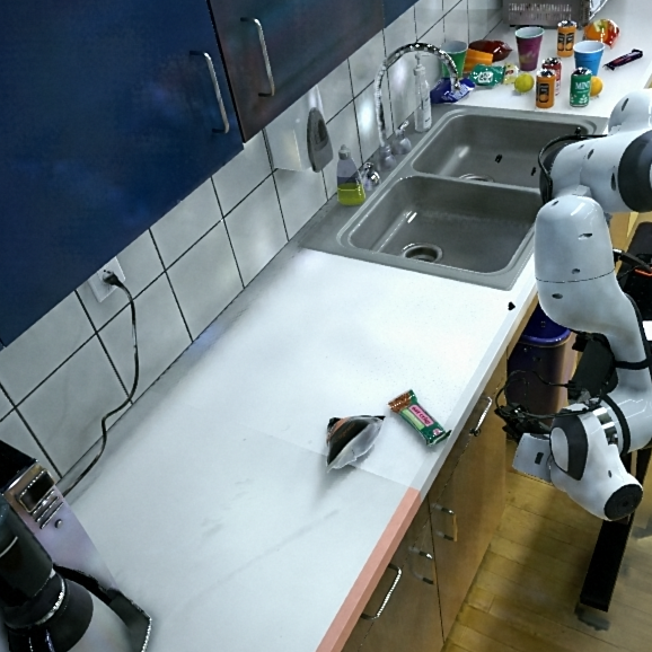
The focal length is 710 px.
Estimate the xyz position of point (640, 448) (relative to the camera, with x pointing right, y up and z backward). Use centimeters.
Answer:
(49.0, -19.1, -110.8)

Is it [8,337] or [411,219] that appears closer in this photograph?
[8,337]

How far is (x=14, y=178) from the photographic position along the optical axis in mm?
699

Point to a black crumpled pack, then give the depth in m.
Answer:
(351, 441), 1.195 m

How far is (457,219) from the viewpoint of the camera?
6.512 ft

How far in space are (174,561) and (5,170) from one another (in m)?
0.725

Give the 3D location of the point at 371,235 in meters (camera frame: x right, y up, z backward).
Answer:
(0.123, 0.244, -1.906)

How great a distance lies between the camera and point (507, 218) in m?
1.911

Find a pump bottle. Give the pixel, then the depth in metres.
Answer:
(425, 121), 2.137 metres

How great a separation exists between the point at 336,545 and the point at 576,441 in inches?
16.15

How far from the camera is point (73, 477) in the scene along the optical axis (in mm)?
1341

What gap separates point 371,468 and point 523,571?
961 mm

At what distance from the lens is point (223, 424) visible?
1.383 metres

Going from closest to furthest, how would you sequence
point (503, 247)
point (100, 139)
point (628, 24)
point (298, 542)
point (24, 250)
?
point (24, 250), point (100, 139), point (298, 542), point (503, 247), point (628, 24)

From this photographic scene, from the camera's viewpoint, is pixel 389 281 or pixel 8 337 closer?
pixel 8 337

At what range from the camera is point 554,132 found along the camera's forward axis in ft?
6.907

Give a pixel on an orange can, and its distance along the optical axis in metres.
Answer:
(549, 79), 2.085 metres

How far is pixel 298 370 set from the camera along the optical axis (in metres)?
1.465

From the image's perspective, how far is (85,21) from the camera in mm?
728

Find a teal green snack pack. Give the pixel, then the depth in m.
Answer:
[482,76], 2.309 m

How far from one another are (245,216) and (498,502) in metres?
1.008
